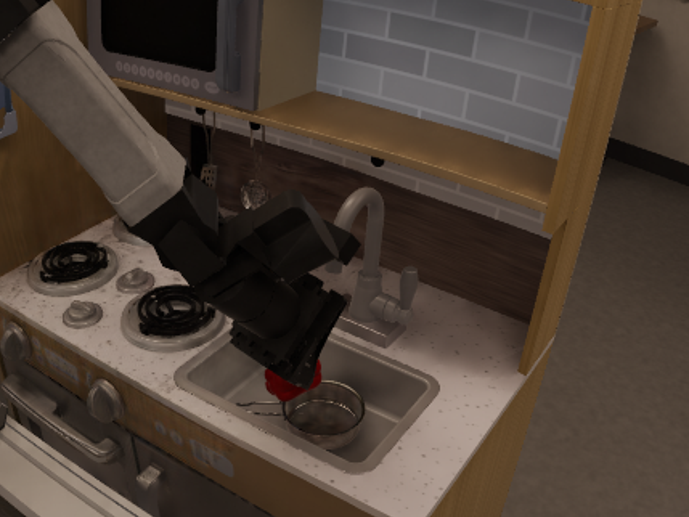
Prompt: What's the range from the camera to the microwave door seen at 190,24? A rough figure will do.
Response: About 0.84 meters.

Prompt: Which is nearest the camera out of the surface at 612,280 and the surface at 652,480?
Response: The surface at 652,480.

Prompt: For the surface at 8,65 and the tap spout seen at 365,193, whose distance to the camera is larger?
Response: The tap spout seen at 365,193.

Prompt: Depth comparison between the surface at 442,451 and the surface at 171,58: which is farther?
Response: The surface at 171,58.

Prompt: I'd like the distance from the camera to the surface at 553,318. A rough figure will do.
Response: About 0.85 meters.

